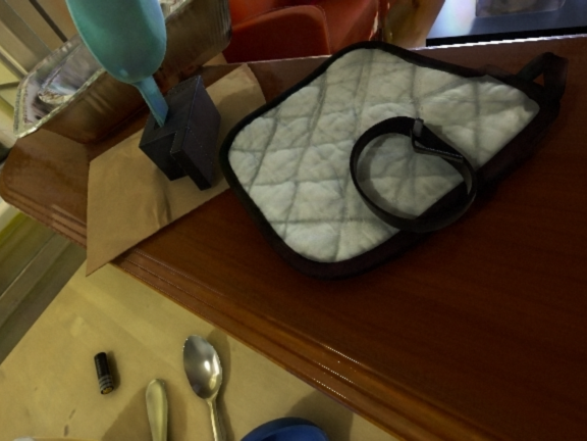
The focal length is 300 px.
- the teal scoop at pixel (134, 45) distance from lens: 0.167 meters
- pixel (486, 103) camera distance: 0.177 meters
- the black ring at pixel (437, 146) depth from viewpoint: 0.168 meters
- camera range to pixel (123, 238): 0.235 meters
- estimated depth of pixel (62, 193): 0.316 meters
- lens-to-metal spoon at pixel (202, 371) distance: 0.316 meters
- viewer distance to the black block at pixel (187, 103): 0.237 meters
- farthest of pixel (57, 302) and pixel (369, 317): pixel (57, 302)
